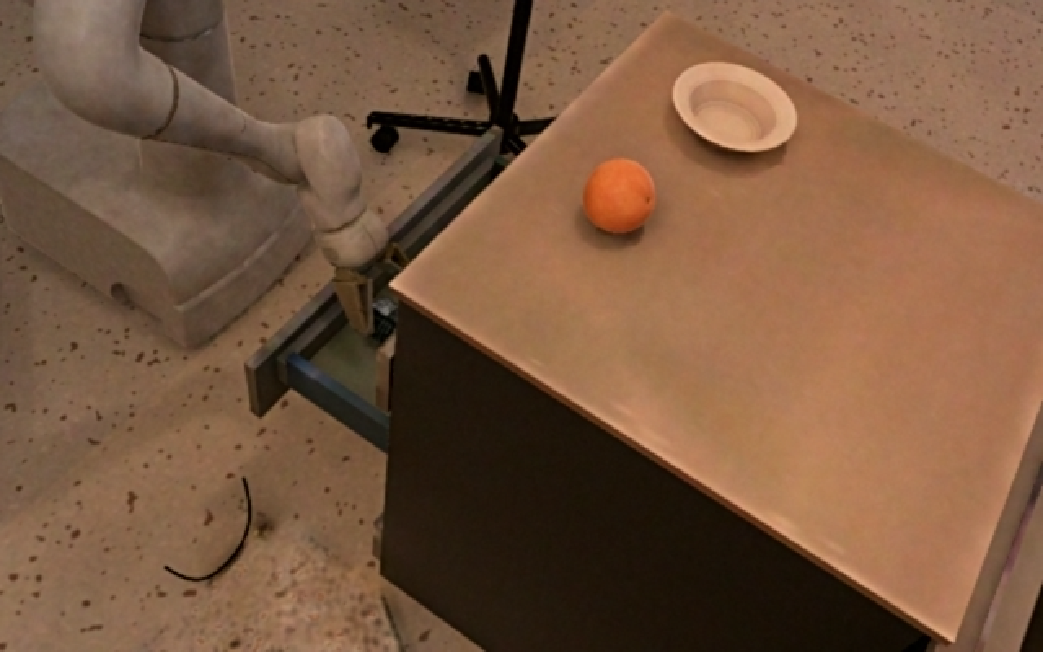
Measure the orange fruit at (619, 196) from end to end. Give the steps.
Physical size ≈ 8.0 cm
Edges: (619, 158), (619, 233)
Size in the image = 233 - 158 = 75 px
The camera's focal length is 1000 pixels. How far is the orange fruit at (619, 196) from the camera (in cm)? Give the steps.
Distance from the camera = focal length * physical size / size in the image = 1000 * 8.0 / 75 = 106.7 cm
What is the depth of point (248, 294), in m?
1.94
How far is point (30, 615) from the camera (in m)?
1.58
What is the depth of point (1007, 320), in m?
1.12
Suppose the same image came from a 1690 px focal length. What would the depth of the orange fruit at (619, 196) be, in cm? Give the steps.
Distance from the camera = focal length * physical size / size in the image = 1690 * 8.0 / 75 = 180.3 cm
